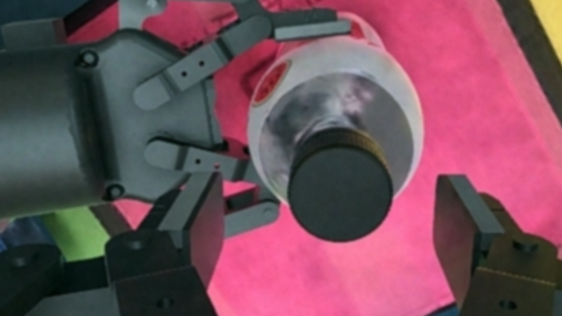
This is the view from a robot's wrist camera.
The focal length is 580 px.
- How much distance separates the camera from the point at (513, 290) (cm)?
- 8.5 cm
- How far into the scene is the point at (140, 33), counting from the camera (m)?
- 0.262 m
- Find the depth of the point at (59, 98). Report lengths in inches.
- 9.6 in
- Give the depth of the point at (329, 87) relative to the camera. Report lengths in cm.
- 18.8 cm
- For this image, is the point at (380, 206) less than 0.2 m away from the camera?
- Yep
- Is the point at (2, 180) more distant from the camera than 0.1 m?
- Yep
